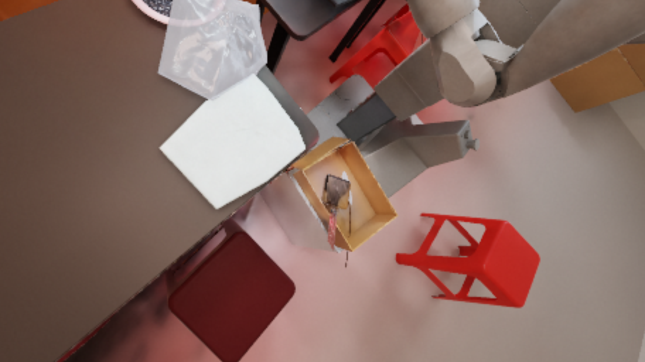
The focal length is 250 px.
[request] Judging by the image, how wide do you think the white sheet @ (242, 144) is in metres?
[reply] 0.242
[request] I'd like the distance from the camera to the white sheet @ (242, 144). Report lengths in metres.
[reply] 0.501
